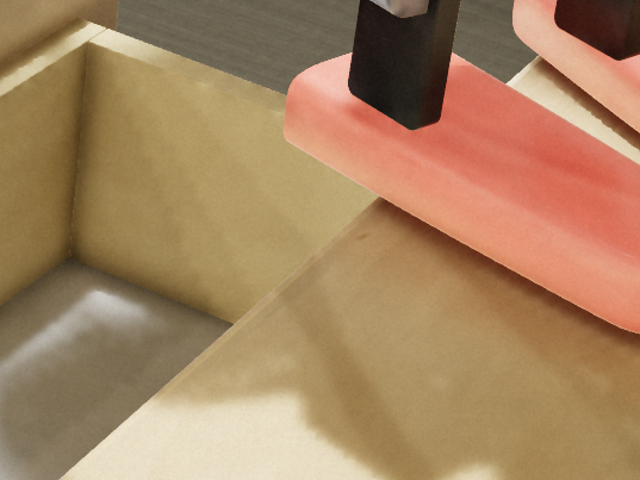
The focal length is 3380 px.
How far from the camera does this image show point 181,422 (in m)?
0.649

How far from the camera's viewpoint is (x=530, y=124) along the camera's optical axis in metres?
0.731

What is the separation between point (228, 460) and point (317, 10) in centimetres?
192.0

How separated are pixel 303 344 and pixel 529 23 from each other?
5.83 inches

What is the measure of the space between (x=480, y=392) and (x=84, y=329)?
0.413 meters

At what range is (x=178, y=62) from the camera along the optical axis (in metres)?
1.060

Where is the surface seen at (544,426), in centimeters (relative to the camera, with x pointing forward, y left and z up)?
(66.3, -4.4, -3.7)

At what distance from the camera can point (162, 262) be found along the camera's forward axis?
1.088 meters

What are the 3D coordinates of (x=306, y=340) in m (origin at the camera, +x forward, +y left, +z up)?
(0.680, 0.003, -0.020)

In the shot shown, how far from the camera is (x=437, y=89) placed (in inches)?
27.21

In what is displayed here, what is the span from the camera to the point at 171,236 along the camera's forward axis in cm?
108.1

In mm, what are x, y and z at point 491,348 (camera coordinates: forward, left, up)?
(686, -35, -22)

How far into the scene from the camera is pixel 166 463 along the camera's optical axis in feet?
2.086

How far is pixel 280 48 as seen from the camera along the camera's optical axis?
97.82 inches

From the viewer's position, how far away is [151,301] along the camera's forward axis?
1089 mm
